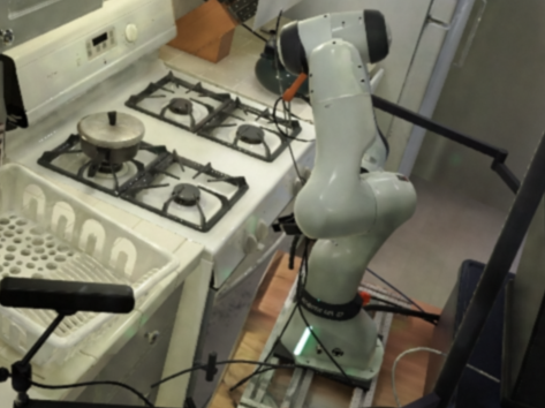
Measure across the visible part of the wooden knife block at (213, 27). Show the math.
True span ≈ 17.4 cm
Edge pixels: (184, 16), (233, 35)
Span in the image = √((233 - 184)² + (35 - 16)²) = 53 px
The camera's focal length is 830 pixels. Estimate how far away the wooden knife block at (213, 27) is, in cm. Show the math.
Distance = focal length × true span / span in the image = 830 × 17.4 / 53 = 272.5 cm
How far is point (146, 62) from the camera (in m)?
2.514
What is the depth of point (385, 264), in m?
3.637
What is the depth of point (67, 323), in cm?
156.2
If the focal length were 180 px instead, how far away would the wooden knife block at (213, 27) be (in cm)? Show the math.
Distance = focal length × true span / span in the image = 180 × 17.4 / 53 = 59.1 cm
